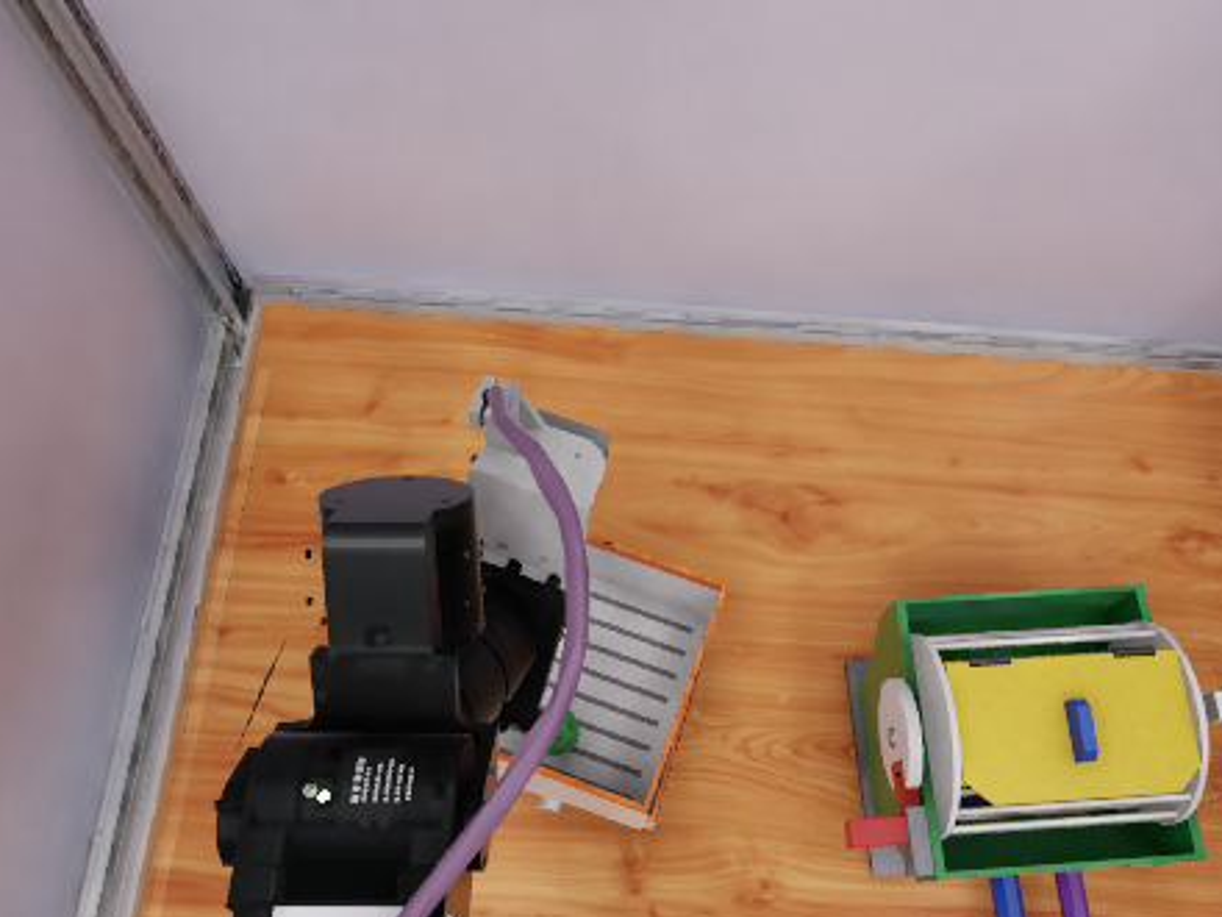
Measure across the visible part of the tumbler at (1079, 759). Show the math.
Real size: about 17.1 cm
Opposite edges: (1069, 589), (1086, 869)
Size in the image = sqrt((1086 - 1069)^2 + (869 - 589)^2) = 281 px
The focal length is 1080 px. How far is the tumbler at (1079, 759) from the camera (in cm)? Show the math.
Distance = focal length * real size / size in the image = 1080 * 17.1 / 281 = 65.7 cm
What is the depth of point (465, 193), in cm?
78.0
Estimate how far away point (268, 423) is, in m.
0.850
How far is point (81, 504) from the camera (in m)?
0.733
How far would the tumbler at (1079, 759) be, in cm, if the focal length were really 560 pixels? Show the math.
Distance = focal length * real size / size in the image = 560 * 17.1 / 281 = 34.1 cm
